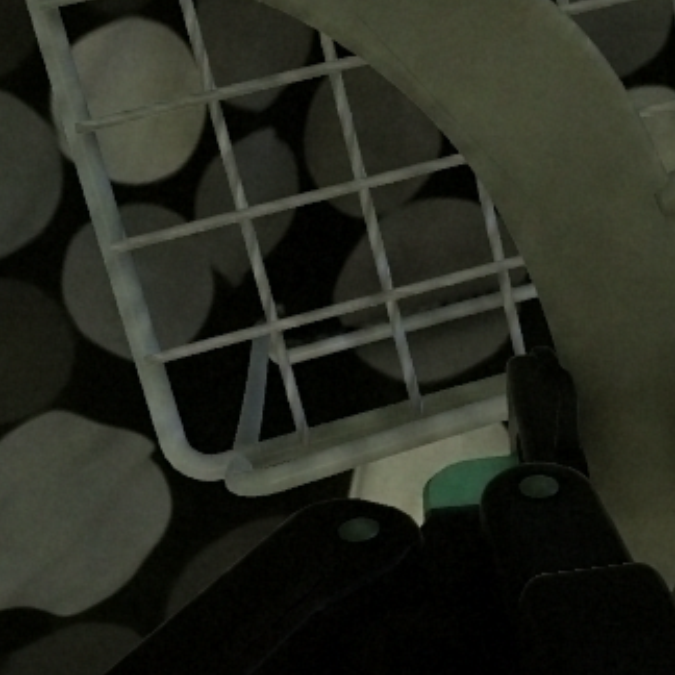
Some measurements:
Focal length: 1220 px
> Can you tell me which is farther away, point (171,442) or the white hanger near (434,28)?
Point (171,442).
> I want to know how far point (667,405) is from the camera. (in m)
0.16 m.
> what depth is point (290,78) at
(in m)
0.26 m.
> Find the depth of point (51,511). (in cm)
45 cm.
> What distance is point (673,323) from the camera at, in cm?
16 cm.
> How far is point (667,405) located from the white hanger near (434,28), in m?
0.06 m.
